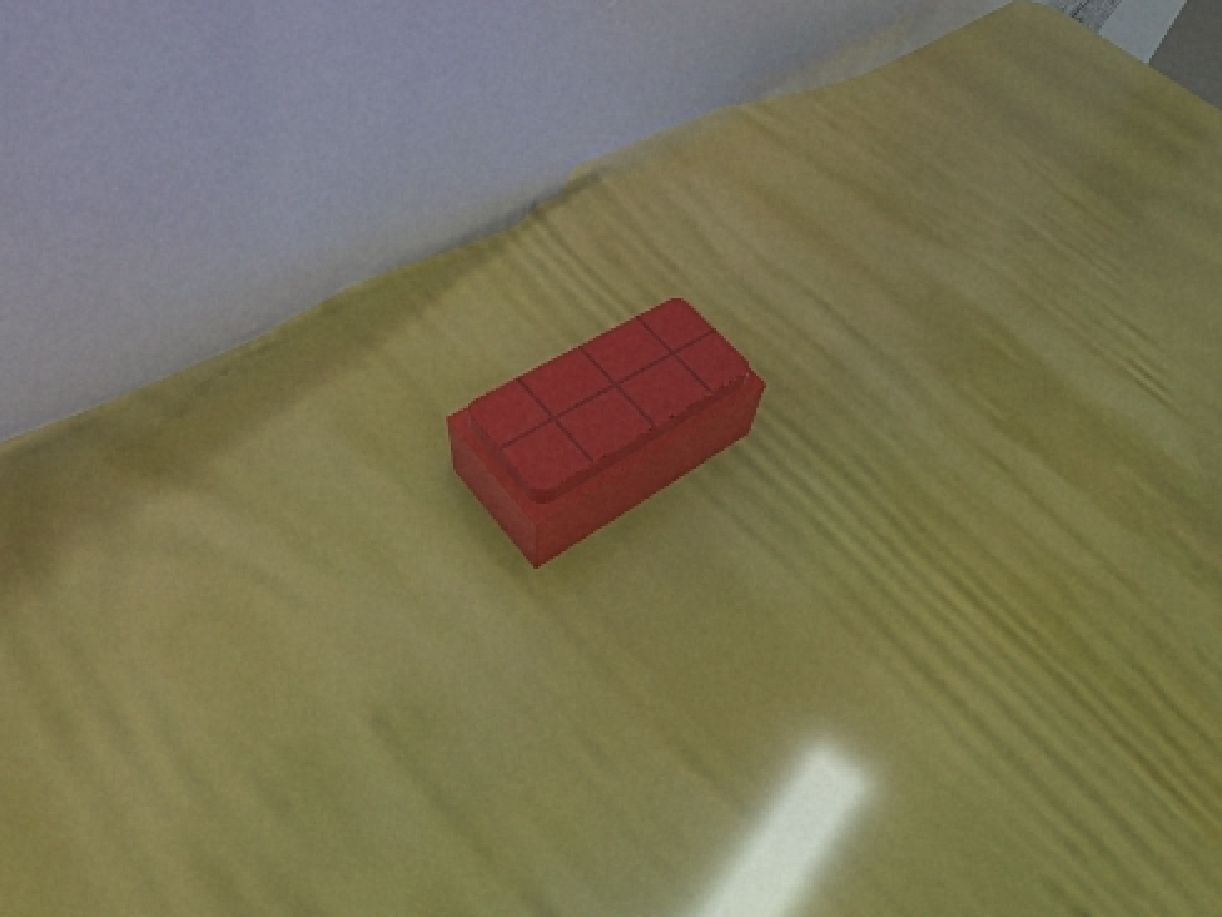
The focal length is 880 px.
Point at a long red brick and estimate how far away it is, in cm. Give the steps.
Position in the image: (604, 392)
Edges: (479, 500), (728, 342)
Size in the image = sqrt((728 - 479)^2 + (500 - 342)^2) = 295 px
Actual size: about 6.5 cm
Depth = focal length * actual size / size in the image = 880 * 6.5 / 295 = 19.4 cm
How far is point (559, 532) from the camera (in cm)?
18.2
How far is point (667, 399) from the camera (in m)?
0.187
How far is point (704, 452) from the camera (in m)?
0.205
